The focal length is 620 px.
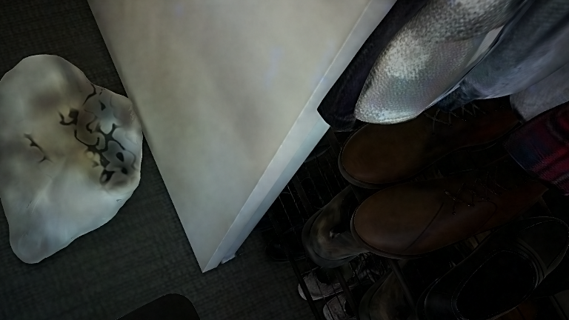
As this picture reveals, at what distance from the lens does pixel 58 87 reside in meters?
1.27

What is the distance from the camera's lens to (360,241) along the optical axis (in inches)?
33.55

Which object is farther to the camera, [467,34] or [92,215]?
[92,215]

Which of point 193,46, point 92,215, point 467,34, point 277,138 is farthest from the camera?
point 92,215

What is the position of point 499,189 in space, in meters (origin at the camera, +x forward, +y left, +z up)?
(0.819, -0.285, -0.039)

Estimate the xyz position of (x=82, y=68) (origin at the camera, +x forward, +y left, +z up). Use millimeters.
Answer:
(1457, 476, 216)

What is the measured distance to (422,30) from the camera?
0.45m

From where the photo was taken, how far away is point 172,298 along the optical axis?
580mm

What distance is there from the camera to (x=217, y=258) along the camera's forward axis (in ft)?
4.07

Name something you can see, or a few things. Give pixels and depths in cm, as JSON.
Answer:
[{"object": "shoe rack", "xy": [298, 274], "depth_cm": 127.2}, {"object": "brown shoe", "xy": [410, 214], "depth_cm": 84.5}]

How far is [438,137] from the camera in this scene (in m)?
0.88

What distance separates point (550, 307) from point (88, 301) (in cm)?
102.7

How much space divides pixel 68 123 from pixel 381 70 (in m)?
0.94

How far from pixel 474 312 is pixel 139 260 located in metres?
0.74

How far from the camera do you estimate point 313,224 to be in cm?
104.4

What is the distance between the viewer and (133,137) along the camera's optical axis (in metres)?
1.34

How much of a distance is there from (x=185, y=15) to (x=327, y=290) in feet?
2.37

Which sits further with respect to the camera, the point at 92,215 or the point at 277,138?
the point at 92,215
